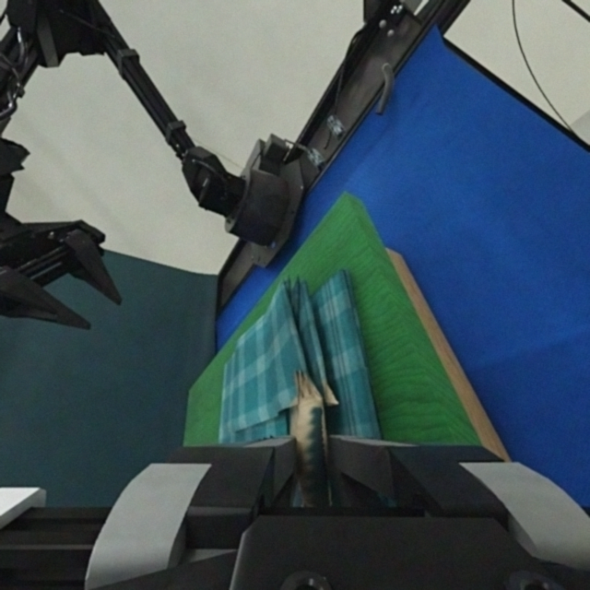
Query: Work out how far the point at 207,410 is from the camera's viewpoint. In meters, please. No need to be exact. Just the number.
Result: 0.40
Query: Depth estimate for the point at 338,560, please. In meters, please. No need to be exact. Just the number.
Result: 0.02
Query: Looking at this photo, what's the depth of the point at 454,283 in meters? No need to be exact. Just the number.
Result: 0.21
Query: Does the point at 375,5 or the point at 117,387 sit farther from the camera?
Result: point at 117,387
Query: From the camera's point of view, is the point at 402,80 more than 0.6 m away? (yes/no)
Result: No
